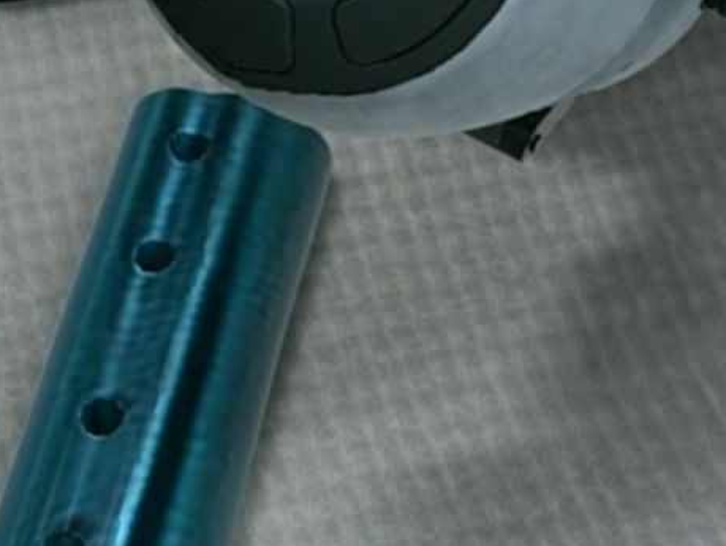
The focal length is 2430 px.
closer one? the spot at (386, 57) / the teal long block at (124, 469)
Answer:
the spot at (386, 57)
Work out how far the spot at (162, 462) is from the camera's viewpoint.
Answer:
approx. 23.9in
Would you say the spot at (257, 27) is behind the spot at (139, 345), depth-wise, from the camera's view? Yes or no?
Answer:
no
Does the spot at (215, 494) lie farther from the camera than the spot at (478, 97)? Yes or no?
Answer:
yes
